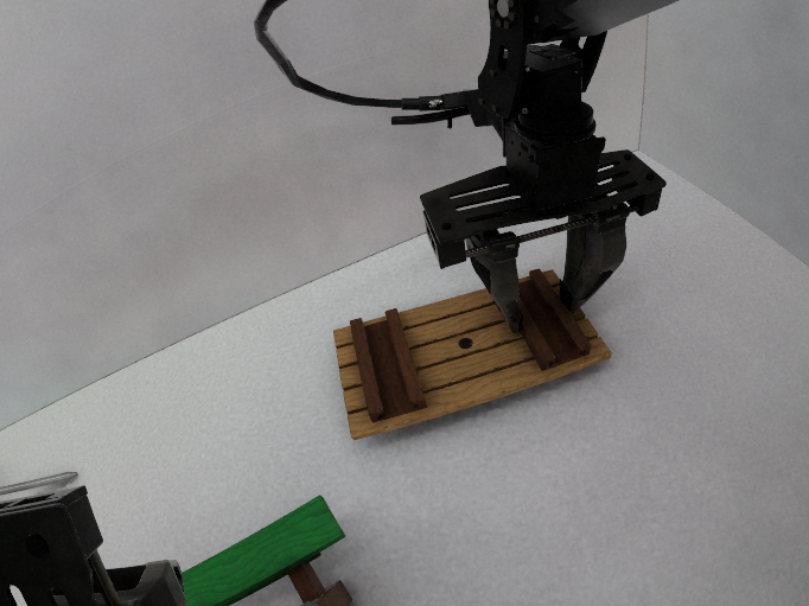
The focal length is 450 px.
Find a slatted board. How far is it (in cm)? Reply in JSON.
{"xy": [383, 391], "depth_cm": 29.8}
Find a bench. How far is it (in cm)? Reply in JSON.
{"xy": [261, 559], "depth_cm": 19.3}
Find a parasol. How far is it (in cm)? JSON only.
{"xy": [52, 479], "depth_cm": 26.2}
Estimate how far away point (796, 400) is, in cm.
27.7
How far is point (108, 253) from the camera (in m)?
0.306
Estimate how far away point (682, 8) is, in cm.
37.7
